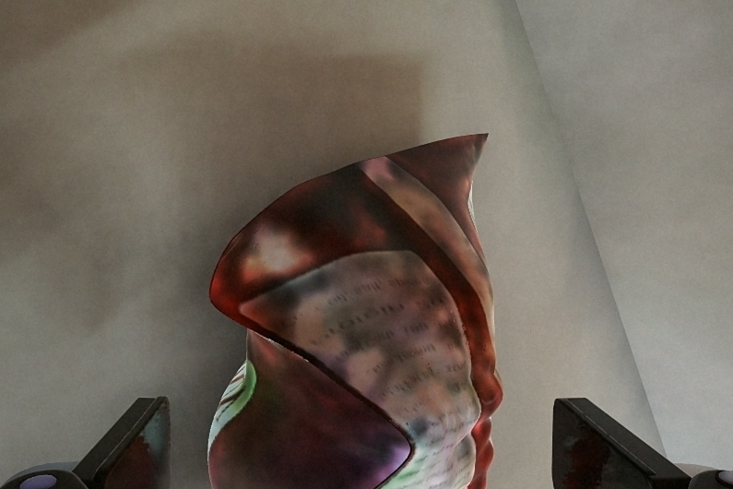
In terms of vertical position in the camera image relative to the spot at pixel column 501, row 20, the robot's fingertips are further down.
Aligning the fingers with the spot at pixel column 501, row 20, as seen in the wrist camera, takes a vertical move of 0.13 m up.
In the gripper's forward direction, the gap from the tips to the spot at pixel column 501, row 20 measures 0.11 m.
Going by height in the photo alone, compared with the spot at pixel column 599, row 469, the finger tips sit higher.
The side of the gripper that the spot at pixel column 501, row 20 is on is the right.
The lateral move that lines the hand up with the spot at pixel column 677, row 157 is 0.15 m right.
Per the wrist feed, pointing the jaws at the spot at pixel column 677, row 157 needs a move up.
